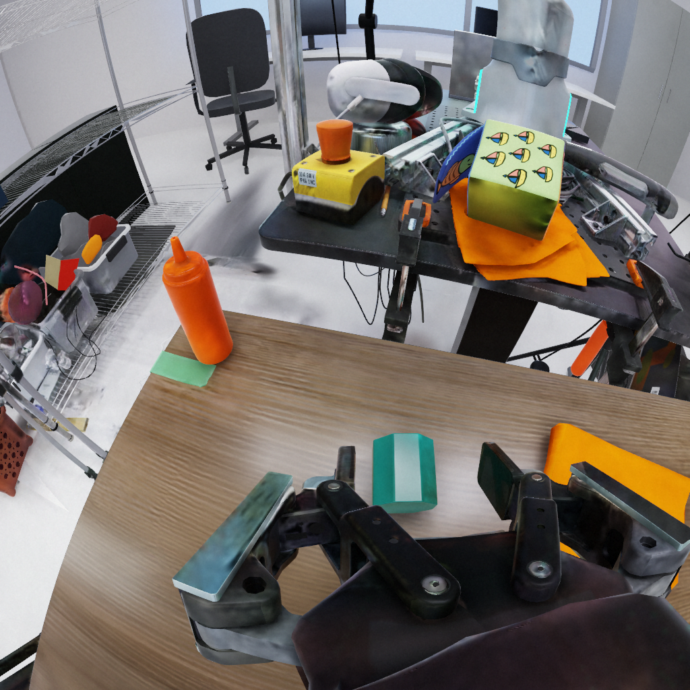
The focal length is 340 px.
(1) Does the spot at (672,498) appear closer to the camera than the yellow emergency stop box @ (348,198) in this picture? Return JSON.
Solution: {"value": true}
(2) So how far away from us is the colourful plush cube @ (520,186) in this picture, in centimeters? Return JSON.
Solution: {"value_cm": 23.1}
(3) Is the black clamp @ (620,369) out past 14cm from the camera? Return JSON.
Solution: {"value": true}
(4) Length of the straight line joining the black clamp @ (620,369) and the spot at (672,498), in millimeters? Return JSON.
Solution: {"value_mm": 162}
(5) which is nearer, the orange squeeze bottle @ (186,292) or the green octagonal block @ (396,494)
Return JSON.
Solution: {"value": "green octagonal block"}
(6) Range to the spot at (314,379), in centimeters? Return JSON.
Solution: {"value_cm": 26.1}
